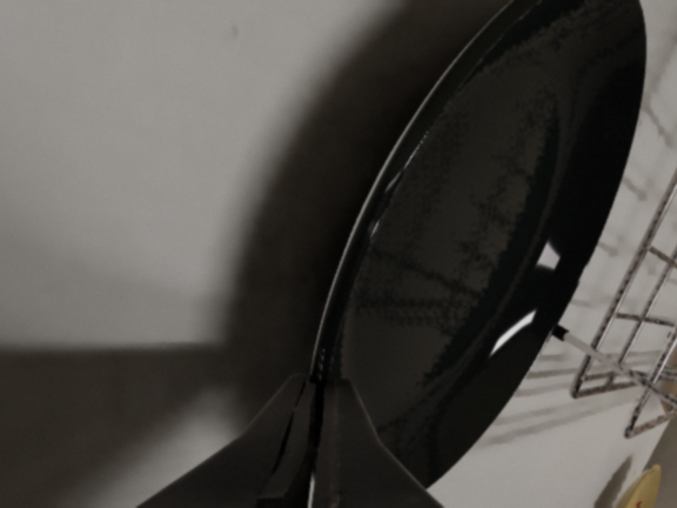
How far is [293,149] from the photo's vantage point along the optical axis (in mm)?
144

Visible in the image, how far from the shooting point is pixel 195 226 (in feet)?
0.44

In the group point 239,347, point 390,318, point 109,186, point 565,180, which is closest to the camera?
point 109,186

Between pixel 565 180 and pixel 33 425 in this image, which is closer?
pixel 33 425

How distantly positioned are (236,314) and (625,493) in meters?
0.69

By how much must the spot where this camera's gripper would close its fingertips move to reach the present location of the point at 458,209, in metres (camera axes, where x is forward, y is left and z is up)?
(0.045, -0.035, 0.035)

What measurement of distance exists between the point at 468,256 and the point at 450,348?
0.04 meters

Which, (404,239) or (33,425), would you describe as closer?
(33,425)

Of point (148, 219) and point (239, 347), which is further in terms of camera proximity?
point (239, 347)

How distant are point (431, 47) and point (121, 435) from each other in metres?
0.11

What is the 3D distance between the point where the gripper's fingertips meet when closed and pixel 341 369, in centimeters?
2.9

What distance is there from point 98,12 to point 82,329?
0.05 metres

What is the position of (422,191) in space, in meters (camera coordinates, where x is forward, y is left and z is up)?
(0.168, -0.020, 0.015)

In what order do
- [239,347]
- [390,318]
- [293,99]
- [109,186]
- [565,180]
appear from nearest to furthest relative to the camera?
[109,186] < [293,99] < [239,347] < [390,318] < [565,180]

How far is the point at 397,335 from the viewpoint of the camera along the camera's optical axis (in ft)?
0.63

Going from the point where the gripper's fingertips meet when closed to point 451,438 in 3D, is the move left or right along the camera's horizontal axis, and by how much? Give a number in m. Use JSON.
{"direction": "right", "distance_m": 0.041}

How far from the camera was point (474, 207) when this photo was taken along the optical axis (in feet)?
0.64

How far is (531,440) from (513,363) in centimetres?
17.2

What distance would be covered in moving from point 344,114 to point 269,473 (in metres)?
0.08

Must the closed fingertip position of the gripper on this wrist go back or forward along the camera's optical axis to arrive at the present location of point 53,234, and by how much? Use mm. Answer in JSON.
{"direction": "back", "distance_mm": 33}

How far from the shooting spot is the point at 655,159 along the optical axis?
1.148 feet

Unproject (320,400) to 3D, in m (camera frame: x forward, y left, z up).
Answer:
(0.141, 0.004, -0.029)

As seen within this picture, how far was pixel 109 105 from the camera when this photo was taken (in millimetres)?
109

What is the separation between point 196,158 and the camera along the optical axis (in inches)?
4.97

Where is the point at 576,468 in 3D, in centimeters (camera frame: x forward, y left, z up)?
(55.3, -18.3, -16.5)

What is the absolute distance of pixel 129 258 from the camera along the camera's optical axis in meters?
0.12

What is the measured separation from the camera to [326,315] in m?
0.13
